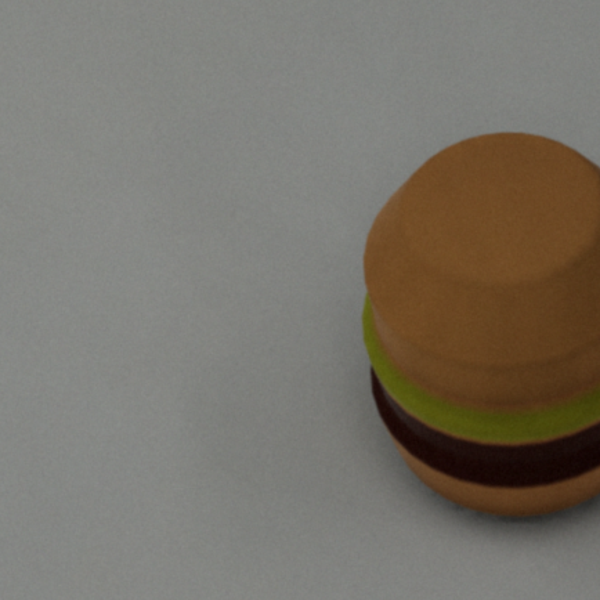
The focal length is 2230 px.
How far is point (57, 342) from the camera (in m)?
0.45
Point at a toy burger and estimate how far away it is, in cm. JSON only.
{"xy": [491, 396], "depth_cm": 37.7}
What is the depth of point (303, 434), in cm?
42.5
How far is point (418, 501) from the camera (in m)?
0.41
